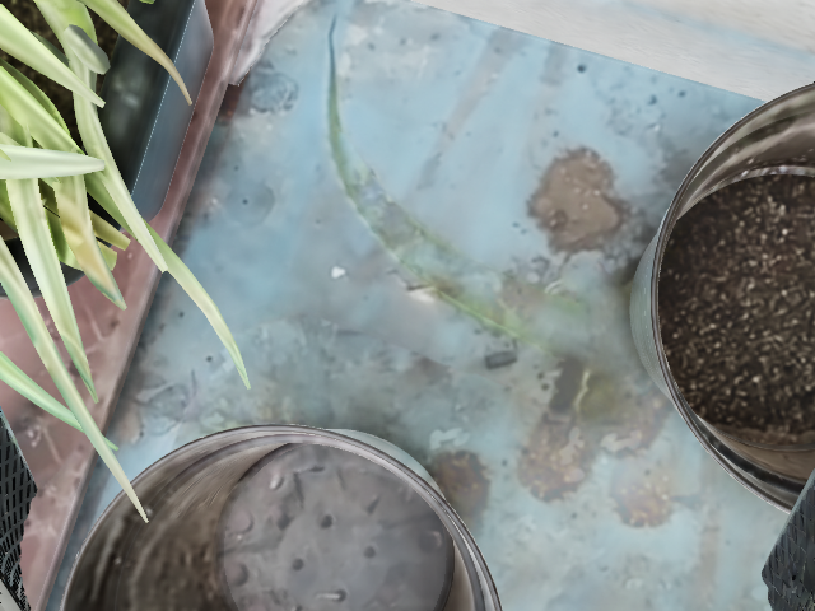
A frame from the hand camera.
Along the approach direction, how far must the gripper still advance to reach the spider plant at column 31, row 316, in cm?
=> approx. 9.0 cm
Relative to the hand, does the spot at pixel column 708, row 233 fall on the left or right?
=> right
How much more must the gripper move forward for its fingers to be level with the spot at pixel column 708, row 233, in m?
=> approx. 0.202 m
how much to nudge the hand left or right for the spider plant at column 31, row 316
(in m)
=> 0.123 m left
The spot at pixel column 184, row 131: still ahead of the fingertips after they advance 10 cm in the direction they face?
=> yep
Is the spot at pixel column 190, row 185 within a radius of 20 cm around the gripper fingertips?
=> nope
